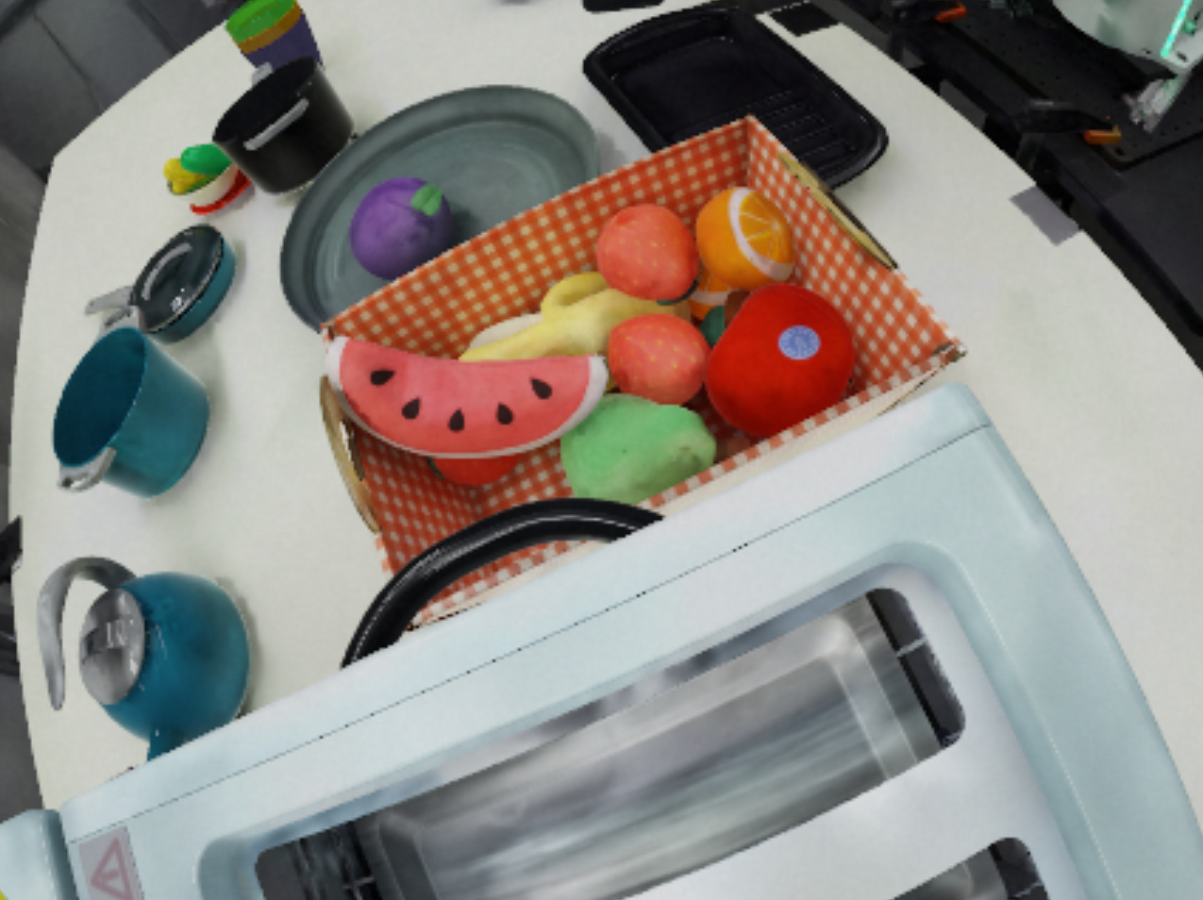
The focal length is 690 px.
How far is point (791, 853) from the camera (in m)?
0.151
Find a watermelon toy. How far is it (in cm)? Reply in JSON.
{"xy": [375, 389], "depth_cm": 29.8}
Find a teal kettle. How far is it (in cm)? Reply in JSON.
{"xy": [191, 618], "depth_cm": 35.3}
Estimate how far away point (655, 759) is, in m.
0.232
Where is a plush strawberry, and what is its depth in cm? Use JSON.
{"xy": [643, 239], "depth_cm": 33.0}
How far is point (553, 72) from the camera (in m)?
0.517
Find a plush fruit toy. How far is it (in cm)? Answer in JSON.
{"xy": [762, 338], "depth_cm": 30.3}
